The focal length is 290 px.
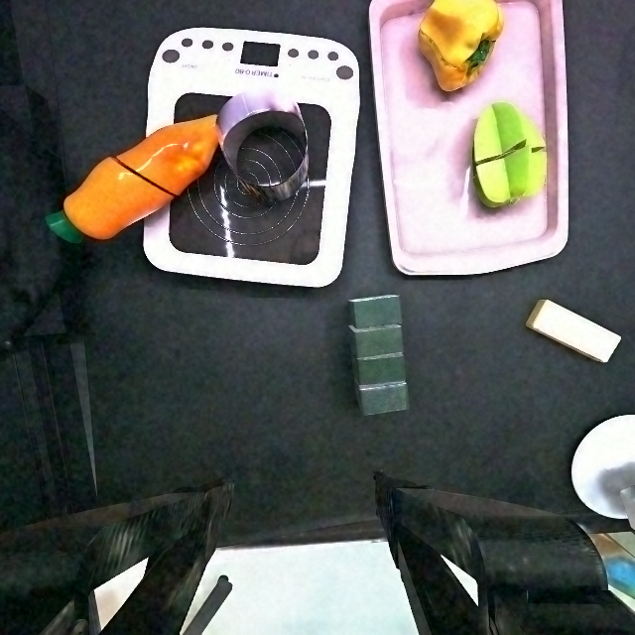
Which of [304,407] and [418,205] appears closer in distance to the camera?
[418,205]

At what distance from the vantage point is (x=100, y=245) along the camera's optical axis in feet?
0.824

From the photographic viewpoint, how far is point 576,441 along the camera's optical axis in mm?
275

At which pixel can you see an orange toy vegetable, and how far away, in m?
(94, 205), 0.179 m

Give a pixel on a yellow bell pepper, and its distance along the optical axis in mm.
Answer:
[450, 43], 201 mm

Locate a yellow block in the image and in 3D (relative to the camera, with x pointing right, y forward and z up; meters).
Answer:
(587, 340), at (0.234, 0.254, -0.020)

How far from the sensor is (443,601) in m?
0.077

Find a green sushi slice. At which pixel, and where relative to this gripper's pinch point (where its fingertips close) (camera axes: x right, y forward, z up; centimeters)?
(396, 395), offset (6.7, 10.4, 1.1)

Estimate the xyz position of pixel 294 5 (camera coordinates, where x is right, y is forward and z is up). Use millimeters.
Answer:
(-19, 233, 249)

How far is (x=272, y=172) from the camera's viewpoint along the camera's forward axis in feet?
0.701

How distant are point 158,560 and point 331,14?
0.354 m

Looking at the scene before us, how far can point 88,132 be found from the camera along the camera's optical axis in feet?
0.791

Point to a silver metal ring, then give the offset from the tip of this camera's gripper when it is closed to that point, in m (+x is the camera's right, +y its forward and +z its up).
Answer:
[244, 113], offset (-0.030, 0.017, 0.171)

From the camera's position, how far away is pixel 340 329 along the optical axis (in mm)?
261

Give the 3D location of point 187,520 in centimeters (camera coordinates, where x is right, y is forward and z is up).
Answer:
(-3.8, 8.6, -6.0)

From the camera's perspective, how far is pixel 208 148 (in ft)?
0.627

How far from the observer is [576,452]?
26.5cm

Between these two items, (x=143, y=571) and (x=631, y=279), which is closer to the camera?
(x=631, y=279)

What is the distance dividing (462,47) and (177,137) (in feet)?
0.654

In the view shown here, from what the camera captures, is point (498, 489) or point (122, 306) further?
point (498, 489)

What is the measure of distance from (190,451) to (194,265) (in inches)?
6.87

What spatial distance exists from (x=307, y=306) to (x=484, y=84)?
0.757 feet

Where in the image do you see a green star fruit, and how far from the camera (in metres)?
[496,190], 0.219 metres
